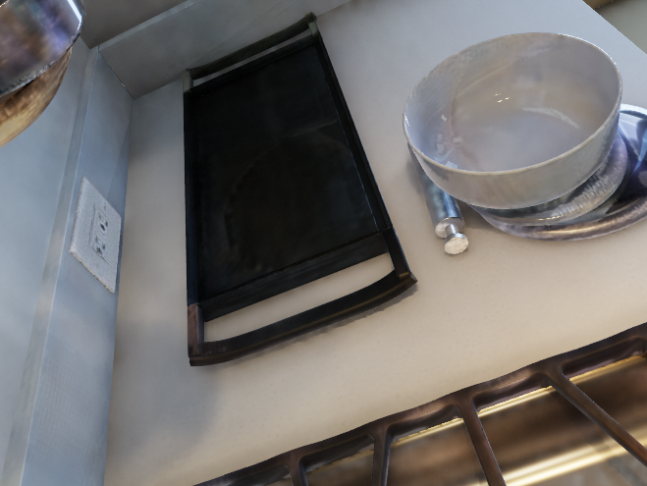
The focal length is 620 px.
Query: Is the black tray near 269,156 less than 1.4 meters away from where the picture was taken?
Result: Yes.
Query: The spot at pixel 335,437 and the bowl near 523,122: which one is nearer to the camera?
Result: spot at pixel 335,437
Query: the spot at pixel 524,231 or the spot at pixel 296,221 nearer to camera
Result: spot at pixel 524,231
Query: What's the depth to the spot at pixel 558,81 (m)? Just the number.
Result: 0.577
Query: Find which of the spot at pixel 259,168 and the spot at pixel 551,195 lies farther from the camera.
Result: spot at pixel 259,168
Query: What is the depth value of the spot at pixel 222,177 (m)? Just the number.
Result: 0.736
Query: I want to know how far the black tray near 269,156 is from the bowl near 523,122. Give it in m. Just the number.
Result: 0.289
